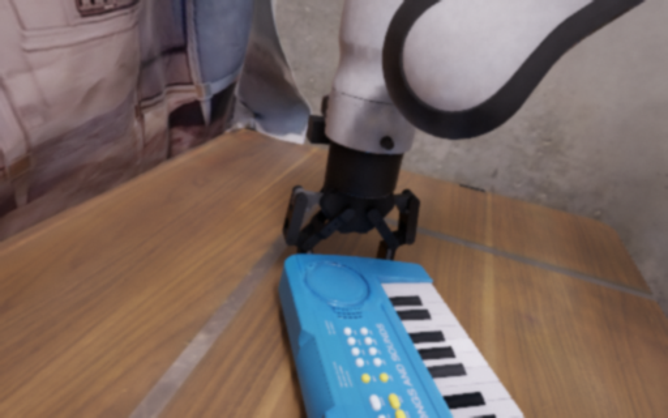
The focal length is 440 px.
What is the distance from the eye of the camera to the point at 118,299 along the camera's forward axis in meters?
0.420

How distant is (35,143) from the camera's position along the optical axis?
43.4cm

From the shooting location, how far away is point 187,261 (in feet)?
1.602

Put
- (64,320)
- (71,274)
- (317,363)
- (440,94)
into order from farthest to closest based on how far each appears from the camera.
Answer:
(71,274)
(64,320)
(317,363)
(440,94)

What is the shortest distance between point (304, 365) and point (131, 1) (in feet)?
1.404

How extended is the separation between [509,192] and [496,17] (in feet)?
2.054

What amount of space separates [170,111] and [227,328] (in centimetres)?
44.5

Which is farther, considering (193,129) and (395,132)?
(193,129)

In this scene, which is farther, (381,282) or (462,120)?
(381,282)

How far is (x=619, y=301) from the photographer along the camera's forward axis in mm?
558

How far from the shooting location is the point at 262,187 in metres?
0.683

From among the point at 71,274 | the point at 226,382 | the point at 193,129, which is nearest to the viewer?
the point at 226,382

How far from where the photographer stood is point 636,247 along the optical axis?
0.780m

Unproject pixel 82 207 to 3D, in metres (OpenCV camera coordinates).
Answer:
(-0.319, -0.002, 0.553)

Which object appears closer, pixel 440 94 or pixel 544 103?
pixel 440 94

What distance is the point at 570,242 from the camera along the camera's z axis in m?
0.685

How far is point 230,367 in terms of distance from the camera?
37.1 cm

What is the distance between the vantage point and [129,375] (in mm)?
349

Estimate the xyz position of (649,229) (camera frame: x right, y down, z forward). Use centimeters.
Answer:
(55.1, 3.5, 76.1)

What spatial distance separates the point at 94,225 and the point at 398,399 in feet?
1.348

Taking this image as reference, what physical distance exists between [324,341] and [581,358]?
28.9cm

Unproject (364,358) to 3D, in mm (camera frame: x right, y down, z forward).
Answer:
(24, 116, 339)

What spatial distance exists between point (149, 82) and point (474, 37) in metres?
0.495
